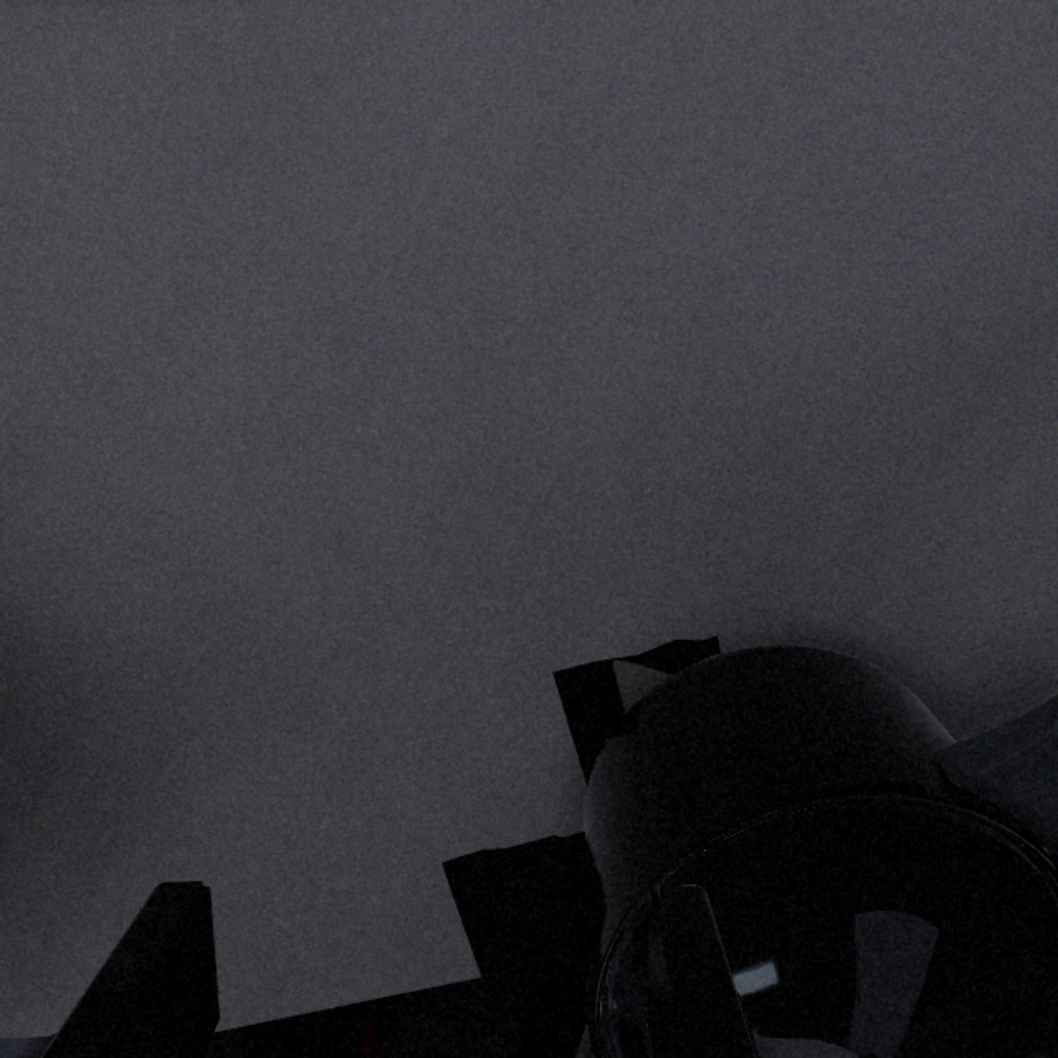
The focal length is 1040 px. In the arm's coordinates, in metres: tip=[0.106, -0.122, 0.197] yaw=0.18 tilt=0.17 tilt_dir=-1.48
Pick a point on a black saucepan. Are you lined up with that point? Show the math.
Black saucepan: pixel (671, 781)
Where the gripper would land: (492, 515)
Error right in the picture ≈ 0.045 m
Error up in the picture ≈ -0.044 m
Picture right, in the arm's axes = (cos(yaw), sin(yaw)) = (cos(0.18), sin(0.18)) = (0.984, 0.179)
Picture up, in the arm's axes = (-sin(yaw), cos(yaw)) = (-0.179, 0.984)
Move = error right × picture right + error up × picture up = 0.045 × (0.984, 0.179) + (-0.044) × (-0.179, 0.984) = (0.052, -0.035) m
New position = tip + move = (0.106, -0.122) + (0.052, -0.035) = (0.158, -0.157) m
Length of the move = √(0.052² + (-0.035)²) = 0.063 m
Lined up (within 0.02 m)? 0.063 ≥ 0.02, so no
